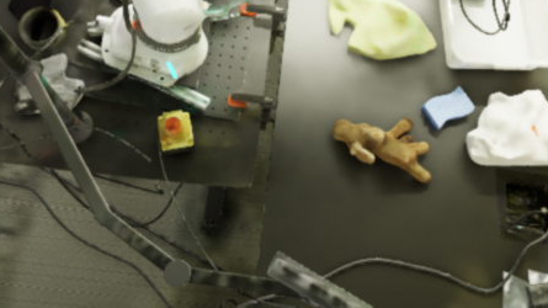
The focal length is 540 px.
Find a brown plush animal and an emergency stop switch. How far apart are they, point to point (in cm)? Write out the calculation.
Brown plush animal: pixel (408, 157), depth ≈ 117.0 cm
Emergency stop switch: pixel (174, 141), depth ≈ 108.5 cm
Difference across the image ≈ 49.1 cm
Depth difference = 117.0 - 108.5 = 8.5 cm
Straight-line distance = sqrt(difference across the image^2 + depth difference^2) = sqrt(49.1^2 + 8.5^2) = 49.8 cm
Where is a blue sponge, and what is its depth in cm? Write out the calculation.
Pixel: (456, 101)
Edge pixels: (426, 118), (467, 97)
Size in the image = sqrt((467 - 426)^2 + (118 - 97)^2) = 46 px
Real size ≈ 11.4 cm
Depth = focal length * real size / size in the image = 540 * 11.4 / 46 = 133.8 cm
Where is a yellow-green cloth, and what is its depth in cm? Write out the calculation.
Pixel: (366, 11)
Edge pixels: (328, 13), (435, 43)
Size in the image = sqrt((435 - 328)^2 + (43 - 13)^2) = 111 px
Real size ≈ 27.9 cm
Depth = focal length * real size / size in the image = 540 * 27.9 / 111 = 135.7 cm
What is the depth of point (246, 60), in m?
1.225
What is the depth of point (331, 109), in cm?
128.0
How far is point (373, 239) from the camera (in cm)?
118.9
